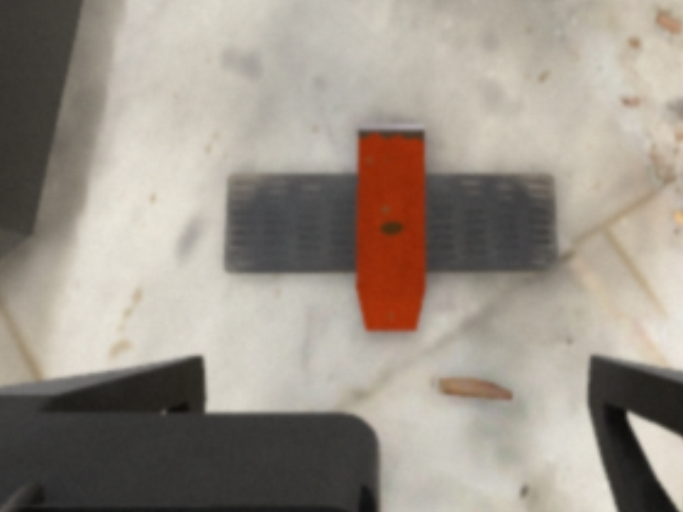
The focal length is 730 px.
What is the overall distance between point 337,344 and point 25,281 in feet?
0.523

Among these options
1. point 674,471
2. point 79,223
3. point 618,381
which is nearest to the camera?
point 618,381

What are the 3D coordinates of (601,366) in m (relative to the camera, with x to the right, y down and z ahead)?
(0.063, 0.027, 0.176)

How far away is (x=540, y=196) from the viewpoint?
1.181ft

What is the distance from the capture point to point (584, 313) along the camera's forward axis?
14.11 inches

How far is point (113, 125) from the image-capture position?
0.387 m

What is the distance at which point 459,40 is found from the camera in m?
0.377

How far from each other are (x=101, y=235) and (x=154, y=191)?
0.034 metres

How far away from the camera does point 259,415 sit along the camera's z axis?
4.51 inches

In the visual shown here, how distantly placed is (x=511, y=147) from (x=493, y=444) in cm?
14.8

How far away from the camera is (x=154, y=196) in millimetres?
382

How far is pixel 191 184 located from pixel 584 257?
0.668ft

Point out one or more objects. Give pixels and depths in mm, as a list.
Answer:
- orange plane iron (396,254): 361 mm
- sharpening stone (508,232): 360 mm
- wood shaving (464,388): 358 mm

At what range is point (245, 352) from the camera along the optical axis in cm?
37.1

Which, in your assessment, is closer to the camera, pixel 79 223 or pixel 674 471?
pixel 674 471

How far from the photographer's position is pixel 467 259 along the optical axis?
36.0 cm

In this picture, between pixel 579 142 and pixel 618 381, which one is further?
pixel 579 142

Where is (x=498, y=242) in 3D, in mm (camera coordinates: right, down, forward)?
(79, -7, 360)
